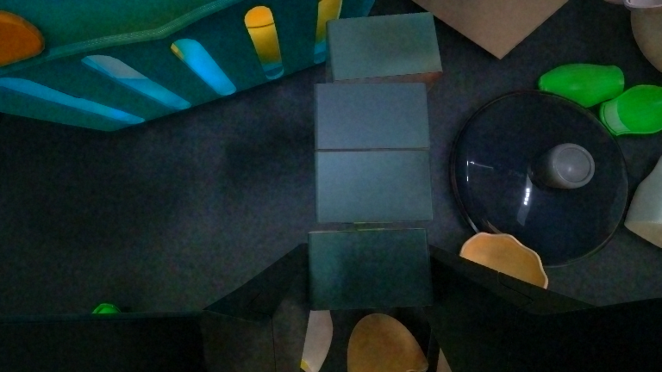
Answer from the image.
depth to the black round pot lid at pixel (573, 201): 165mm
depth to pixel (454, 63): 197mm
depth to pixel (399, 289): 77mm
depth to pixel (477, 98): 193mm
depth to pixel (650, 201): 168mm
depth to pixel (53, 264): 170mm
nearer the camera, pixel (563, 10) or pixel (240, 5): pixel (240, 5)
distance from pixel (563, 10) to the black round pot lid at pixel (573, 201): 150mm
